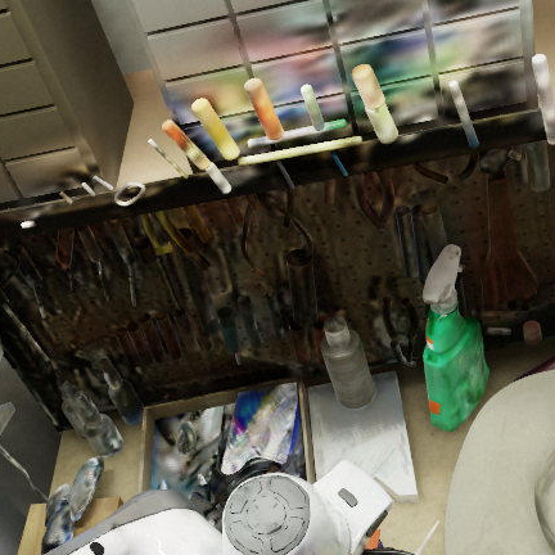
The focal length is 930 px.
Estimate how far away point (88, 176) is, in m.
0.876
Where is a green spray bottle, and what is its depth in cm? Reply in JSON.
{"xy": [459, 386], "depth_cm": 123.4}
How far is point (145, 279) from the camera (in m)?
1.260
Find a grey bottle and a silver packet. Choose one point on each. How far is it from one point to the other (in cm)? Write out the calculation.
Grey bottle: pixel (352, 384), depth ≈ 128.0 cm
Silver packet: pixel (276, 424), depth ≈ 131.5 cm
Difference across the image ≈ 12.1 cm
Depth difference = 131.5 − 128.0 = 3.5 cm
Total distance = √(difference across the image² + depth difference²) = √(12.1² + 3.5²) = 12.6 cm
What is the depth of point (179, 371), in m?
1.396
